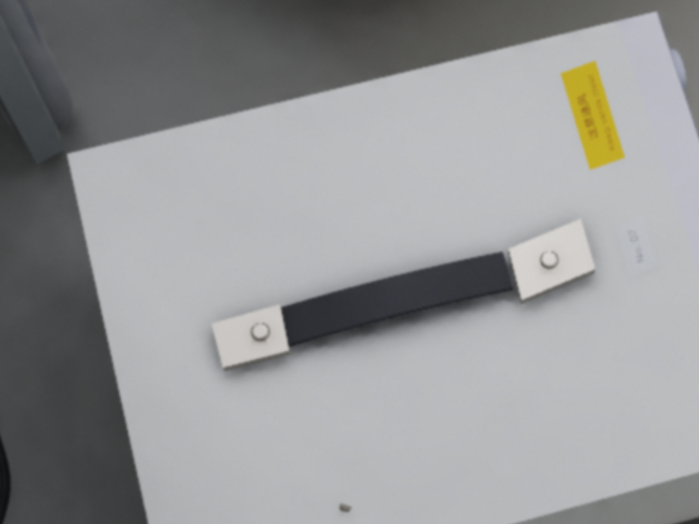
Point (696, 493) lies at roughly 1052 mm from the camera.
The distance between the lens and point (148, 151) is 1050 mm.
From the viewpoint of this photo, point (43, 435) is 1186 mm away.
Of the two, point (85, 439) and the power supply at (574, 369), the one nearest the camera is the power supply at (574, 369).
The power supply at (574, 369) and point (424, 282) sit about 88 mm from each other.
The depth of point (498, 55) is 1057 mm.
